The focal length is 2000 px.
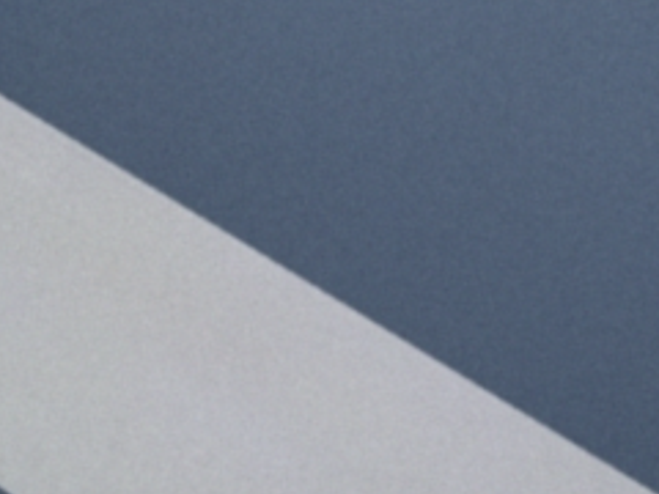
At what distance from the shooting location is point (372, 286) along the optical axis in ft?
2.999

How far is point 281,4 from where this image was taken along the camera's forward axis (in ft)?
2.862

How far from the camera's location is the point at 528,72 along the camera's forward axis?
2.716 feet

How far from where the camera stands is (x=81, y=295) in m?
0.506

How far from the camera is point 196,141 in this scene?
3.043 ft

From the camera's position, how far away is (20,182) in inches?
20.97

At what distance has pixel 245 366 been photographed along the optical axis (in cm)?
50.5

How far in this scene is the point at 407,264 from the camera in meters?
0.899

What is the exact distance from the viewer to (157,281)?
520 mm
